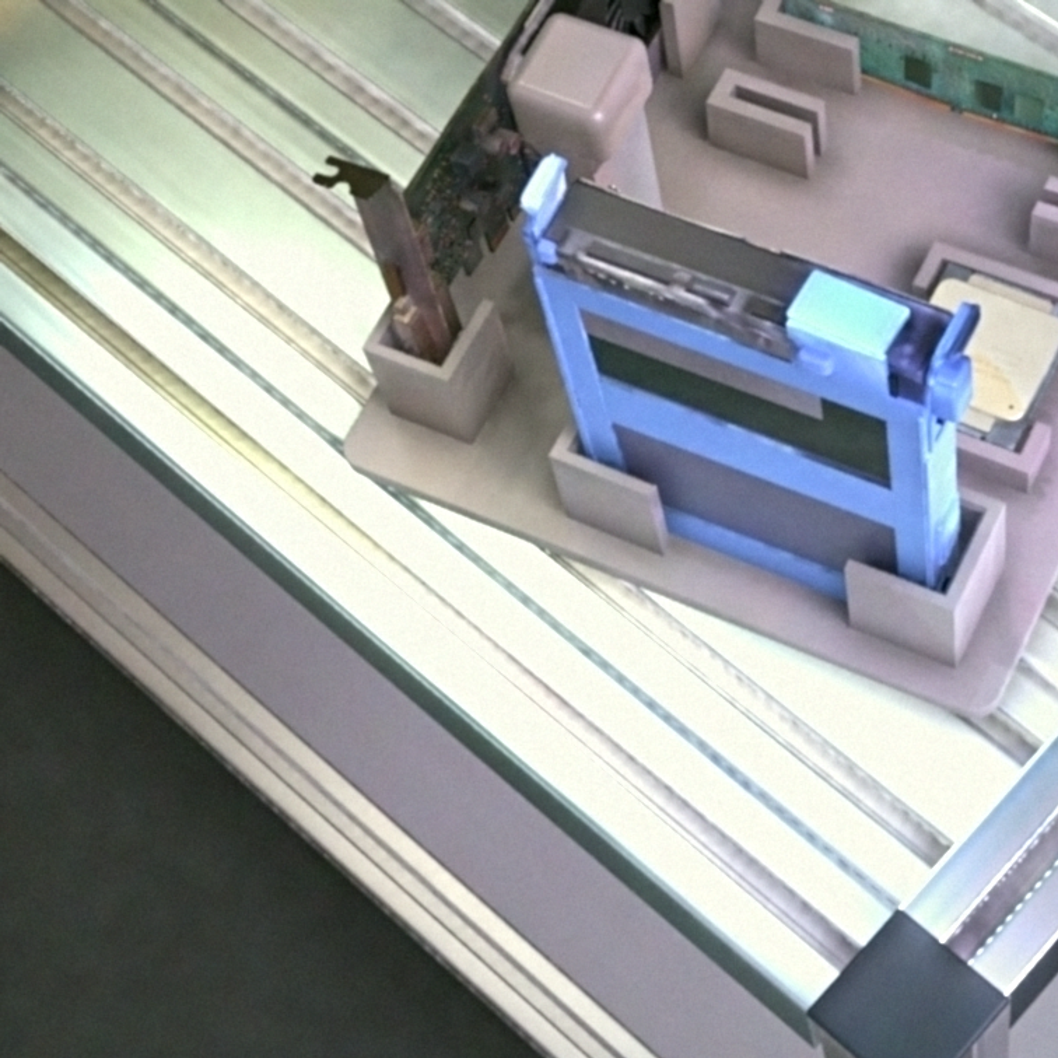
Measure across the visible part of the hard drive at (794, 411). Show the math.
Real size: about 11.4 cm
Edges: (547, 323), (955, 468)
Apparent size = sqrt((955 - 547)^2 + (468 - 323)^2) = 433 px
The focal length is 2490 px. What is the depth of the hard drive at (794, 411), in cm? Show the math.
Depth = focal length * real size / apparent size = 2490 * 11.4 / 433 = 65.6 cm
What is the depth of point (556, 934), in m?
1.420
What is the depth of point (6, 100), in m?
0.874
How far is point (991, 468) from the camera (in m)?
0.740
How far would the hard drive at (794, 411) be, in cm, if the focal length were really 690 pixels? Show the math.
Depth = focal length * real size / apparent size = 690 * 11.4 / 433 = 18.2 cm
